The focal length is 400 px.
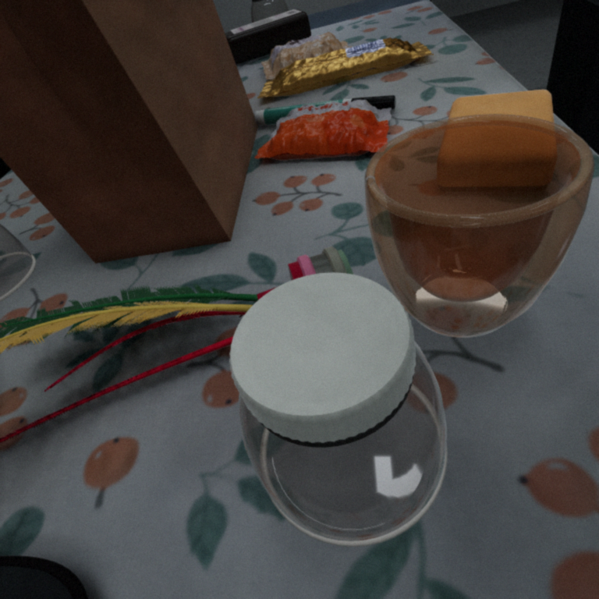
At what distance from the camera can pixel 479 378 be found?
0.172 m

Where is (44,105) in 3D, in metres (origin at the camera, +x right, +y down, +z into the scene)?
(-0.150, -0.114, 0.235)

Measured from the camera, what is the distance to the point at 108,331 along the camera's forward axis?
0.251 m

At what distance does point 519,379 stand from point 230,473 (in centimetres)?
12.8

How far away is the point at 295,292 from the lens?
0.428 feet

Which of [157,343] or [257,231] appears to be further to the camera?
[257,231]

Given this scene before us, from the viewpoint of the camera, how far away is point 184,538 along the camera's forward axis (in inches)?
6.04

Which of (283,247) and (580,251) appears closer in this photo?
(580,251)

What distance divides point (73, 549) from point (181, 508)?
0.149 ft

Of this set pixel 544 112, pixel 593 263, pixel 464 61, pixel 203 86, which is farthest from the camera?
pixel 464 61

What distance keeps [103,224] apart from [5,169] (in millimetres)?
592

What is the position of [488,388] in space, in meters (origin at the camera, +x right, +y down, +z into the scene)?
(0.080, 0.038, 0.168)

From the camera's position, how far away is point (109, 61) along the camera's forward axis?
0.673ft

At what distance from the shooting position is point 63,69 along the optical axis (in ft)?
0.716

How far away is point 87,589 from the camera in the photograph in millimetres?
148

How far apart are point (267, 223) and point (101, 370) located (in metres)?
0.149

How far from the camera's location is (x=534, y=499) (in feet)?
0.448
